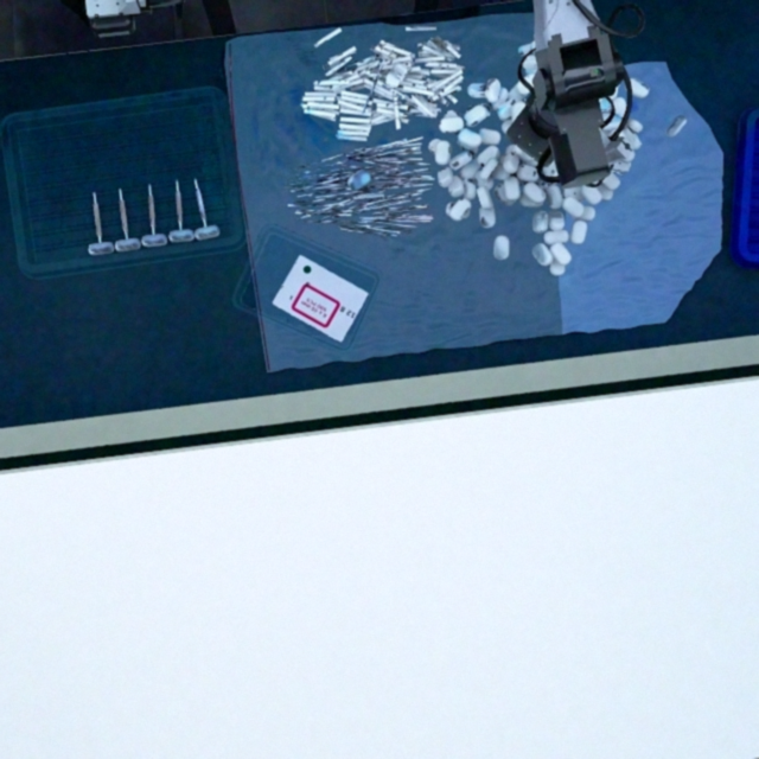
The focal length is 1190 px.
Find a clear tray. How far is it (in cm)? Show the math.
Pixel: (49, 235)
Endpoints: (9, 198), (238, 166)
Size in pixels = √((238 − 9)² + (198 − 166)²) = 231 px
True size ≈ 30.2 cm
Depth = focal length × true size ÷ size in pixels = 1190 × 30.2 ÷ 231 = 155.6 cm
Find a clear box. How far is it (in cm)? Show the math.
Pixel: (268, 244)
Endpoints: (246, 262), (368, 315)
Size in pixels = √((368 − 246)² + (315 − 262)²) = 133 px
True size ≈ 17.5 cm
Depth = focal length × true size ÷ size in pixels = 1190 × 17.5 ÷ 133 = 156.6 cm
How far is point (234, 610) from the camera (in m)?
1.129
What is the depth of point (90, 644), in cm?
112.3
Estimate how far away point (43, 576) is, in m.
1.124
